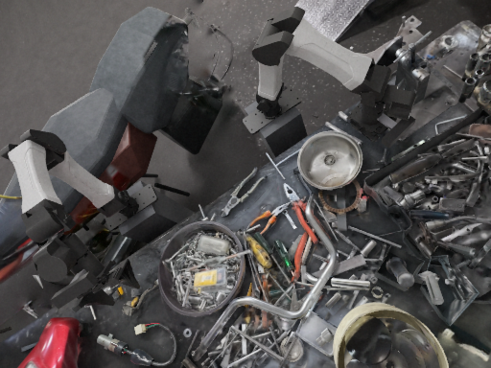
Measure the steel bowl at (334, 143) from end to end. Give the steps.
True size ≈ 17.8 cm
Endpoints: (297, 160), (363, 160)
Size in pixels = 363 - 297 = 66 px
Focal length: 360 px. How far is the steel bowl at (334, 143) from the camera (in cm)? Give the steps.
Distance from the camera = focal length × true size / size in pixels = 360 × 17.8 / 66 = 97.1 cm
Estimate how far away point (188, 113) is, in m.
1.720
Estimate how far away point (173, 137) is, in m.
1.720
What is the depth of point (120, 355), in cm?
105.6
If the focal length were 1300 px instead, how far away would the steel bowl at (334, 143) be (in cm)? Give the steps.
Distance from the camera = focal length × true size / size in pixels = 1300 × 17.8 / 66 = 350.6 cm
